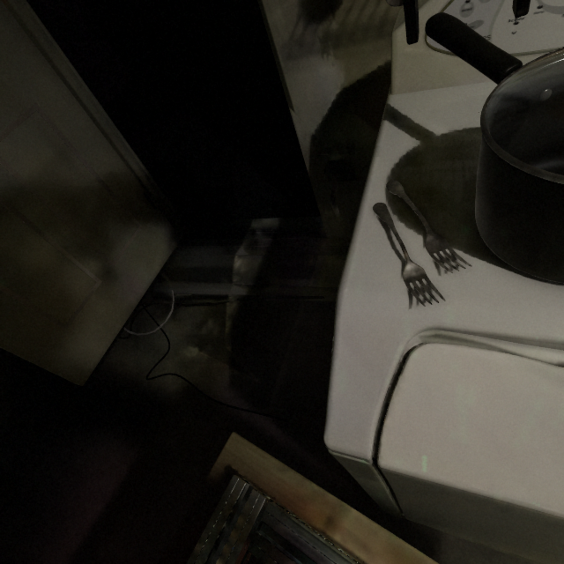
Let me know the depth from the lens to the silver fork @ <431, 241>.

0.390 metres.

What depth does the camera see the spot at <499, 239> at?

0.333 metres.

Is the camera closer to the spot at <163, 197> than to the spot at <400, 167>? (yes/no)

No.

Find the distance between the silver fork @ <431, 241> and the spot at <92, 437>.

1.583 metres.

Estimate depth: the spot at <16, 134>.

1.055 metres.

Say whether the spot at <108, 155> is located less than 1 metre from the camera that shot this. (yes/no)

No.

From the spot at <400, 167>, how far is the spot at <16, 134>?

1.158 metres.

